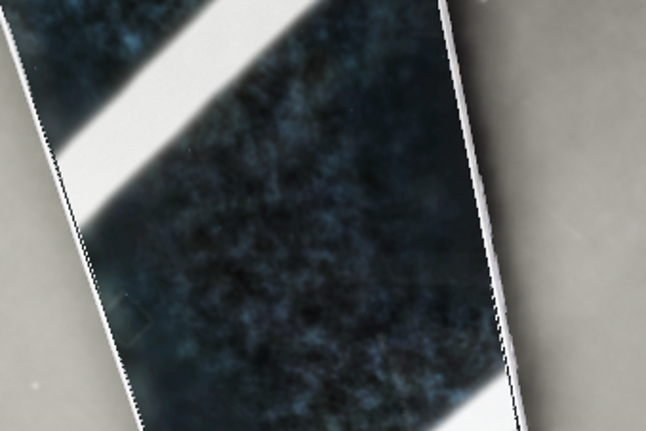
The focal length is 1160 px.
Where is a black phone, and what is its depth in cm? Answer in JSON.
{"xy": [258, 233], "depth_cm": 20.1}
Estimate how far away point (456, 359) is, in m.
0.212
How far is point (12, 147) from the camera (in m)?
0.205
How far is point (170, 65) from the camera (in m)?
0.190
